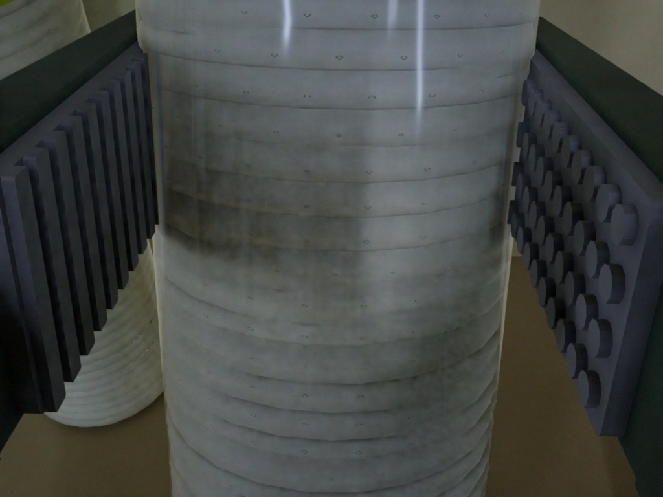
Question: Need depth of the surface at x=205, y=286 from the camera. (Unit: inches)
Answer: 3.7 inches

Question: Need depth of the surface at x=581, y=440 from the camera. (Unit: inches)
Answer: 9.5 inches

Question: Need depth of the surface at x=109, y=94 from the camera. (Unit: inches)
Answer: 3.1 inches

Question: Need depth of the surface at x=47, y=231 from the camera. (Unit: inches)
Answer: 2.5 inches

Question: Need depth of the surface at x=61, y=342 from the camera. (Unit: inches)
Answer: 2.6 inches

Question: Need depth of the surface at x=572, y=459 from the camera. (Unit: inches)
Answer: 9.3 inches

